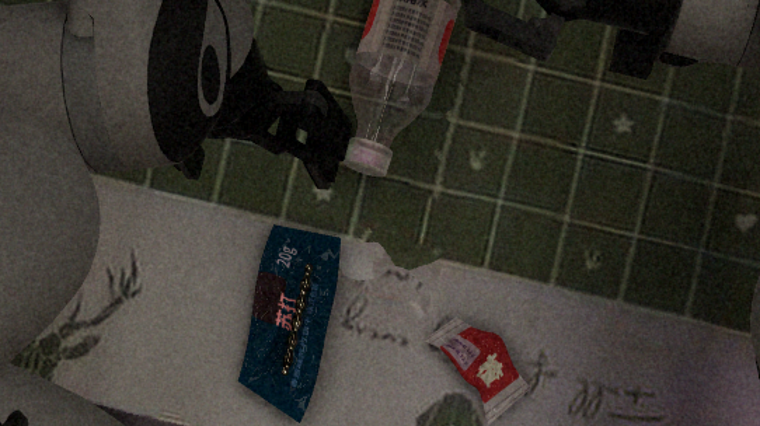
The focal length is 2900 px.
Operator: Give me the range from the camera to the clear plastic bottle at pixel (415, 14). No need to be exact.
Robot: roughly 2.0 m
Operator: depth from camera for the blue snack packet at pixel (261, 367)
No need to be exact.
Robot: roughly 2.0 m
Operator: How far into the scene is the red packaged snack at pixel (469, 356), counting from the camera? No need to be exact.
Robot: roughly 2.0 m
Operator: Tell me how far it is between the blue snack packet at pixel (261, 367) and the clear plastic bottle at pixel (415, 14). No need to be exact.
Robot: roughly 0.3 m
